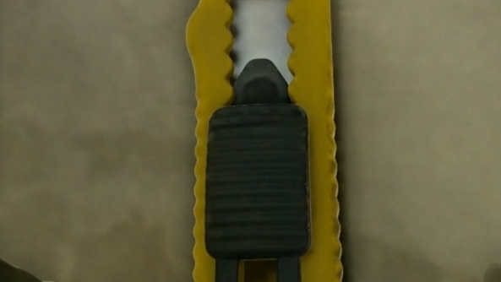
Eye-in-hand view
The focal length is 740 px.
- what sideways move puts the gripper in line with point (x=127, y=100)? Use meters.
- From here, 0.025 meters to the left.
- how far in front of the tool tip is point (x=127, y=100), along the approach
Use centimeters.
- 3.8 centimeters.
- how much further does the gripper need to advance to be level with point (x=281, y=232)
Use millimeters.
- 12 millimeters or so.
